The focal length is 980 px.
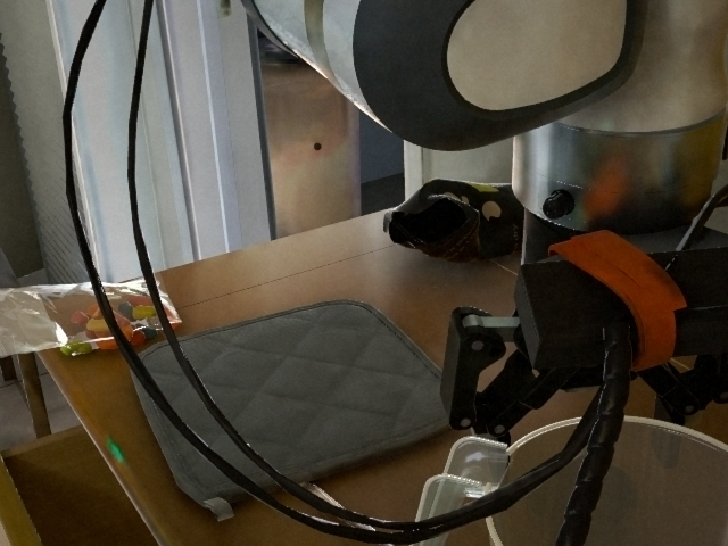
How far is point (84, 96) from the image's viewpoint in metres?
2.00

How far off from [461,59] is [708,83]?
0.12 metres

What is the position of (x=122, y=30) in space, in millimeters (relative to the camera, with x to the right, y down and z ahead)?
(-490, -492, 1987)

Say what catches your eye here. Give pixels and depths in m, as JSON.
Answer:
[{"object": "black snack bag", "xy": [432, 213], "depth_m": 0.971}]

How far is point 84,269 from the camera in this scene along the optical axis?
229.3 centimetres

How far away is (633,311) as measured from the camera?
0.36 meters

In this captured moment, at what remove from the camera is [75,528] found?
83.7cm

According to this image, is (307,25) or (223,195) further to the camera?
(223,195)

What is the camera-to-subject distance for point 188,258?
2003 mm

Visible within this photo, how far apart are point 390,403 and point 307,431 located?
2.52 inches

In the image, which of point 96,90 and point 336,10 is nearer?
point 336,10

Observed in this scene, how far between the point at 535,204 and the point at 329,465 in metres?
0.27

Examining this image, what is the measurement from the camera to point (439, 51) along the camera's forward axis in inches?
12.67

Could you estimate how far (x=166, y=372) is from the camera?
73.3cm

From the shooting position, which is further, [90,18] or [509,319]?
[509,319]

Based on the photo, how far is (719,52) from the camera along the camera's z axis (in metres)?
0.39

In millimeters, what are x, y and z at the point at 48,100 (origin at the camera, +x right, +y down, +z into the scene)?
(-693, -378, 2152)

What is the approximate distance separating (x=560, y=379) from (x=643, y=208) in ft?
0.37
